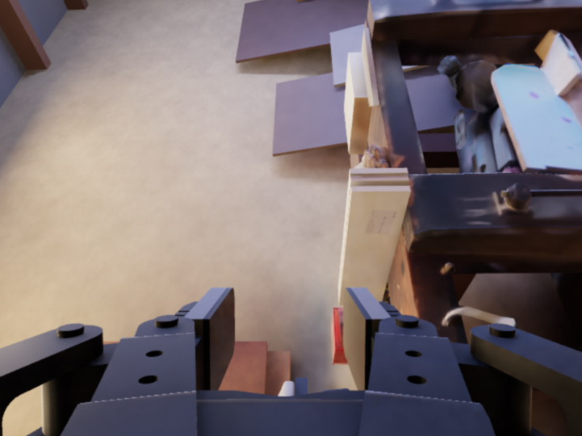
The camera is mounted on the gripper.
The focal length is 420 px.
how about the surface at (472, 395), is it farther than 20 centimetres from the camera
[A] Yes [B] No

B

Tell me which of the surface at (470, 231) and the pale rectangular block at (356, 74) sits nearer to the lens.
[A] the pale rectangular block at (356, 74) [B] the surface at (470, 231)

B

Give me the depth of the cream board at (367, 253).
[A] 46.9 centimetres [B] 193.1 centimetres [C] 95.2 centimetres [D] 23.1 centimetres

C

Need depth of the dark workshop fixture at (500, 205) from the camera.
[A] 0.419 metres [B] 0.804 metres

B

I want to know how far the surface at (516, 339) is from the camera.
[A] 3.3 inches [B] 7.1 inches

A

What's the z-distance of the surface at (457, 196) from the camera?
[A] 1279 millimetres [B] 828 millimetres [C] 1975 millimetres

B

